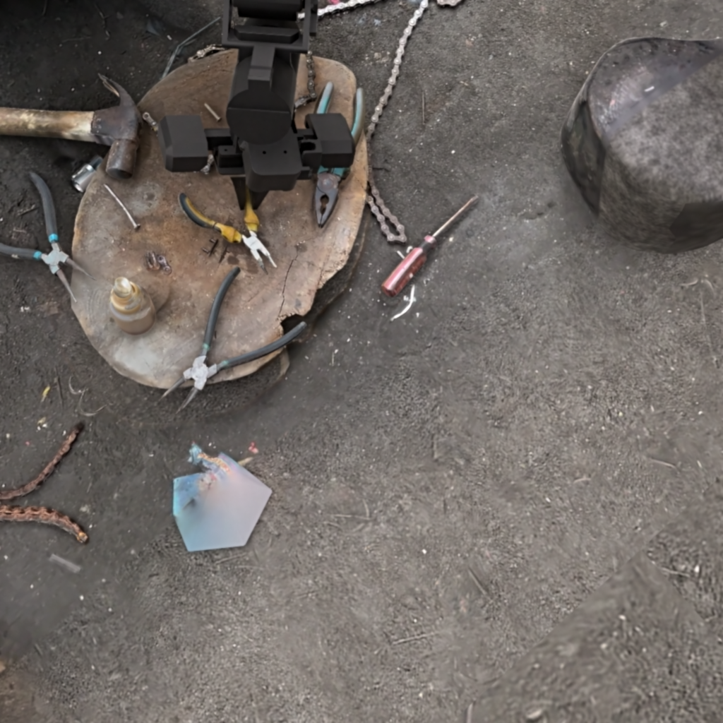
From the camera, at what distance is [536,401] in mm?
1299

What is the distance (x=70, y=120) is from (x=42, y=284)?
17.7 centimetres

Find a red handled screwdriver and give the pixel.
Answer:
[394, 286]

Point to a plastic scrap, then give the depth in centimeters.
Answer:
(209, 506), 124.4 centimeters

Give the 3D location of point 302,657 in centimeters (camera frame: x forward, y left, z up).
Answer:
(122.8, 5.9, -29.8)

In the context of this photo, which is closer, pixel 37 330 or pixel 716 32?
pixel 37 330

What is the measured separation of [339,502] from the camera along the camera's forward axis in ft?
4.105

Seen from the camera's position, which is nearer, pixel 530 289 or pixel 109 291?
pixel 109 291

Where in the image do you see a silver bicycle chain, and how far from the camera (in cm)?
[377,198], 133.7 cm

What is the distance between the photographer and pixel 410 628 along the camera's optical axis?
1.244 metres

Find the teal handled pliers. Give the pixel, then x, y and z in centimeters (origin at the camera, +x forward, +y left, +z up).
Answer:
(327, 188), at (127.3, 3.5, 18.0)

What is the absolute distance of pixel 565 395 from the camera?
130.6cm

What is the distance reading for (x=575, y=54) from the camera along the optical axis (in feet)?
4.530

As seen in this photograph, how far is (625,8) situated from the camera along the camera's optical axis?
139.6 centimetres

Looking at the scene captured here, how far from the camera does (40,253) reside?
1262mm

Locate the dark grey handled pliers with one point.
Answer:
(201, 378)

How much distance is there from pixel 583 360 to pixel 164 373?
0.447 metres

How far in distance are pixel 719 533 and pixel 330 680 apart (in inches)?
17.22

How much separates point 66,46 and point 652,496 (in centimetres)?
80.4

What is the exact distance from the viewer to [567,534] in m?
1.278

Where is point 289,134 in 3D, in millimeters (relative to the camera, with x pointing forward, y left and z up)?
(1141, 68, 212)
